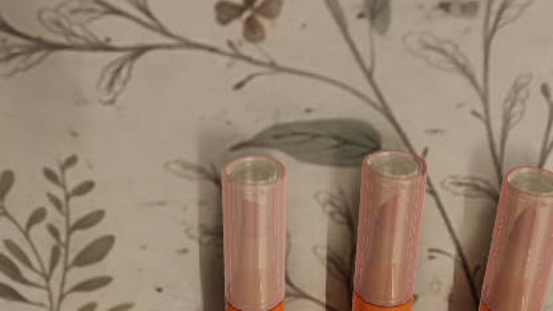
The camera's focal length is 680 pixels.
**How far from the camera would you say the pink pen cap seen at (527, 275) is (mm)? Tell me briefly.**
The pink pen cap seen at (527, 275) sits about 160 millimeters away.

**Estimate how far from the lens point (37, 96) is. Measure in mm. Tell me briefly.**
About 154 millimeters from the camera.

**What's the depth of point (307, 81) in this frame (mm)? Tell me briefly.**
Roughly 153 millimeters.

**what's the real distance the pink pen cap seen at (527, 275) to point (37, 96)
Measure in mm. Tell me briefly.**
Around 121 millimeters, point to point.

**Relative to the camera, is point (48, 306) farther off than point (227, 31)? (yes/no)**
Yes.

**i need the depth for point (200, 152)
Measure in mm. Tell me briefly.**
Approximately 161 millimeters.

